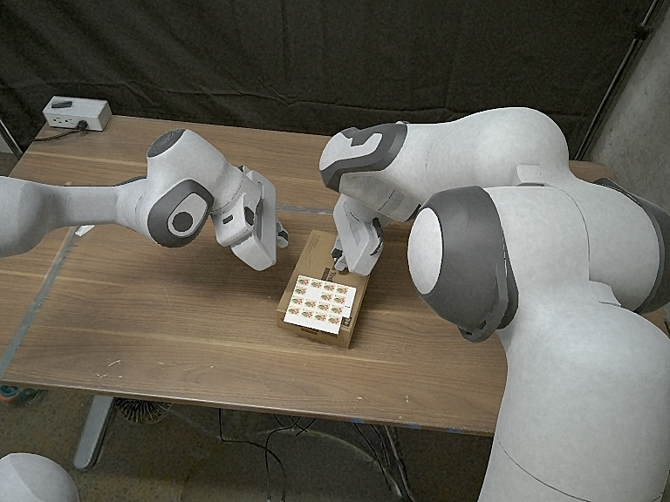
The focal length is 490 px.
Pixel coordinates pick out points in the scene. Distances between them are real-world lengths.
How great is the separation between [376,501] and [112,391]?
3.418 feet

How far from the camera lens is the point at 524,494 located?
1.075ft

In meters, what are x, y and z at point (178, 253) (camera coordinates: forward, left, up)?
(1.049, 0.334, -0.005)

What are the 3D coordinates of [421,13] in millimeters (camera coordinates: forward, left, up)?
(1048, -185, 506)

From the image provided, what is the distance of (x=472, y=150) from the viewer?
1.405 ft

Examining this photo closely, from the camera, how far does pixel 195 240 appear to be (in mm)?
1072

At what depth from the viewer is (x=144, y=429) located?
166.8 cm

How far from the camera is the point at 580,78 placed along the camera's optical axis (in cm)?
116.2

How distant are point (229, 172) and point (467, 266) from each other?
54.6 centimetres

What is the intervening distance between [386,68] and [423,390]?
725mm

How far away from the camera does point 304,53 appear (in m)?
1.120

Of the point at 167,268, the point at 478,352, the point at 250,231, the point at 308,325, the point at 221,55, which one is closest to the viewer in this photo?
the point at 250,231

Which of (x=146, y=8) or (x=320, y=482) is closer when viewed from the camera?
(x=146, y=8)

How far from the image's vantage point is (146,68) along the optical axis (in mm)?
1221

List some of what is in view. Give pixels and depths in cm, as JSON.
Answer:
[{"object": "white power box", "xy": [96, 119], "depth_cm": 123.1}, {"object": "postage stamp sheet", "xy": [308, 306], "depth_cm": 90.2}]

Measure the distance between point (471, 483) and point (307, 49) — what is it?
1.421m

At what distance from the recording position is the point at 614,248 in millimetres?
352

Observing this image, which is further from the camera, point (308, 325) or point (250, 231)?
point (308, 325)
